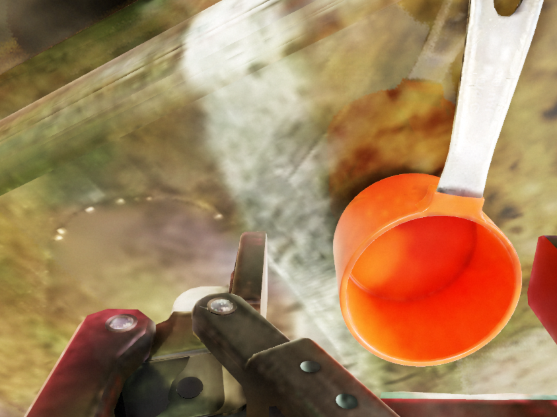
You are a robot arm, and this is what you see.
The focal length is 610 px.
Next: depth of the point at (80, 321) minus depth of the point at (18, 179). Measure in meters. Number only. 0.049
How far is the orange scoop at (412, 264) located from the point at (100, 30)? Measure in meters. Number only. 0.239
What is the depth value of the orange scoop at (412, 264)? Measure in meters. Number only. 0.207
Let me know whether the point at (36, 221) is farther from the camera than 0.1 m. yes
